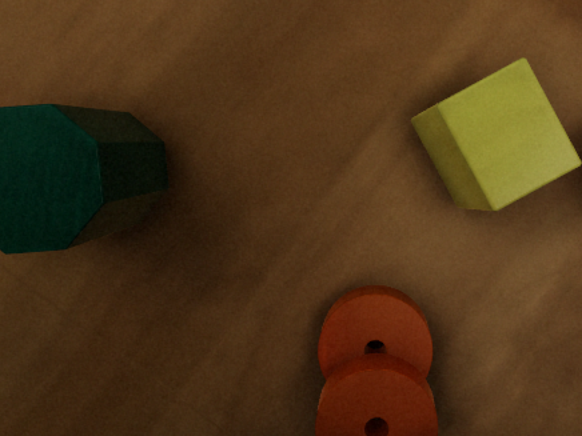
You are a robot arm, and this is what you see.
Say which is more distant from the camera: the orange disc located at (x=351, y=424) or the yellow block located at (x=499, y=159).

orange disc

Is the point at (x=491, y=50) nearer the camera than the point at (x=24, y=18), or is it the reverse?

point at (x=491, y=50)

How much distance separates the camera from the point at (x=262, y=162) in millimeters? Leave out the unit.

160

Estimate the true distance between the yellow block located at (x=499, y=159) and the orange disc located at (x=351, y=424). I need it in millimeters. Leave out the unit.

89

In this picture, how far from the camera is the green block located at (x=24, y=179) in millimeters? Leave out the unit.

133

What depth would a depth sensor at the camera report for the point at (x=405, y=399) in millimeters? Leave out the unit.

143

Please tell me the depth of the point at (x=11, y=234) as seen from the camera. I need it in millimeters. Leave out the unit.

136

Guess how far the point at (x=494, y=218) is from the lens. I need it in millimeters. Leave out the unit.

149

